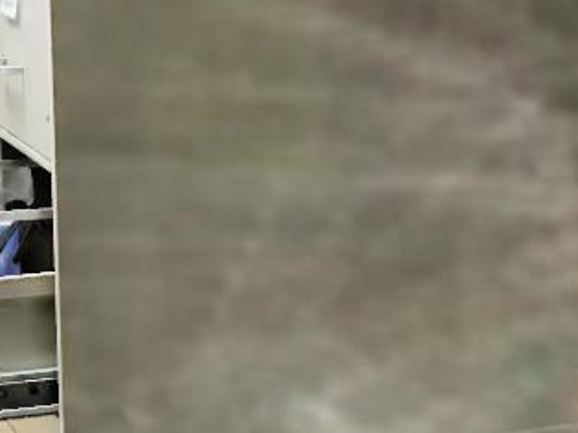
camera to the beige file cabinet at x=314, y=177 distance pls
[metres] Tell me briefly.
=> Around 2.87 m.
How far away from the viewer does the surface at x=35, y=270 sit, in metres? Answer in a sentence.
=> The depth is 3.13 m.
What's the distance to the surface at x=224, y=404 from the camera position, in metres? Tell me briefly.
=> Looks like 2.88 m.
